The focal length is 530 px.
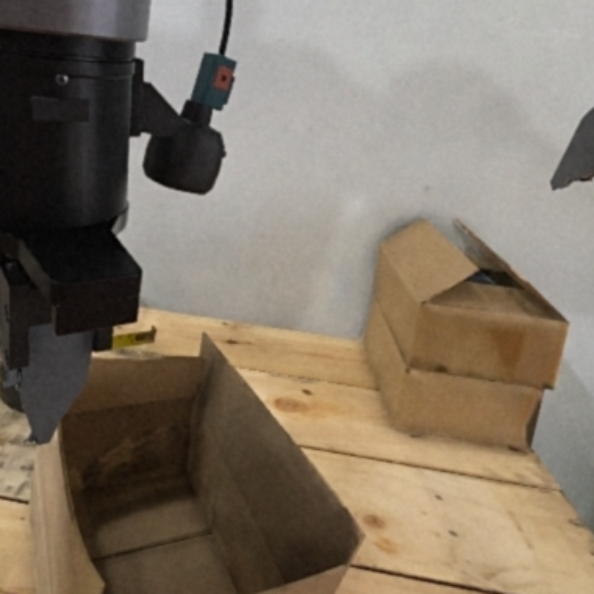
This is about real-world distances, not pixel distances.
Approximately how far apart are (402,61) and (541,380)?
0.340 meters

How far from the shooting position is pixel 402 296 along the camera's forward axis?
21.78 inches

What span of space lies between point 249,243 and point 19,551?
1.320 ft

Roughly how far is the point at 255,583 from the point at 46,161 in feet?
0.884

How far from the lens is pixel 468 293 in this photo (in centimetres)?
53.1

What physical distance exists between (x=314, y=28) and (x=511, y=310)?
0.341 m

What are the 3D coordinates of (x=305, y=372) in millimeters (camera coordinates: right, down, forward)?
(2, 74, 607)

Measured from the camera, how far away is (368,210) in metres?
0.641

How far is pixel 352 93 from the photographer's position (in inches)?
23.02

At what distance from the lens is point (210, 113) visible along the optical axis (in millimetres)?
202

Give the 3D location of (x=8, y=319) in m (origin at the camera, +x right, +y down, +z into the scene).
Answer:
(-0.095, 0.007, 0.162)

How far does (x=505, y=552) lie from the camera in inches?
17.40

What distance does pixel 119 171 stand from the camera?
17.2cm

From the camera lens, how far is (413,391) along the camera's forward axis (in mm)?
529

